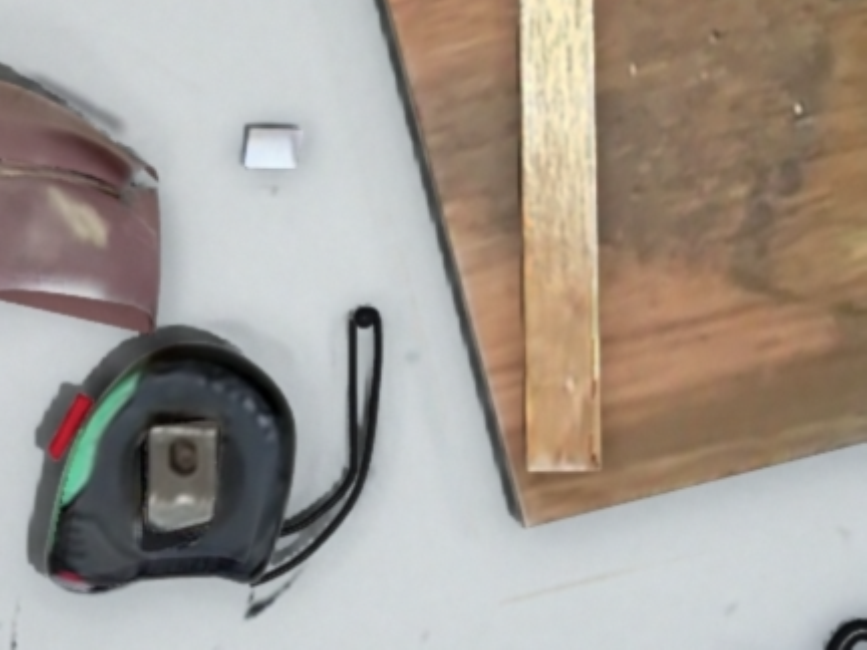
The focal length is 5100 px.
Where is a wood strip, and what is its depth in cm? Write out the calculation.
Pixel: (550, 9)
Edges: (519, 113), (593, 111)
Apparent size = √((593 - 519)² + (113 - 111)²) = 74 px
Physical size ≈ 2.0 cm
Distance = focal length × physical size / apparent size = 5100 × 2.0 / 74 = 137.8 cm
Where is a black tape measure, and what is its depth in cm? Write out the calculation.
Pixel: (201, 424)
Edges: (192, 341), (241, 583)
Apparent size = √((241 - 192)² + (583 - 341)²) = 247 px
Physical size ≈ 6.8 cm
Distance = focal length × physical size / apparent size = 5100 × 6.8 / 247 = 140.4 cm
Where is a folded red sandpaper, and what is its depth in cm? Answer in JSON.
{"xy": [113, 233], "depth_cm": 141.8}
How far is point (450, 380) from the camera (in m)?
1.439
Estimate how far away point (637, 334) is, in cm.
141.5
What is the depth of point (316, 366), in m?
1.440
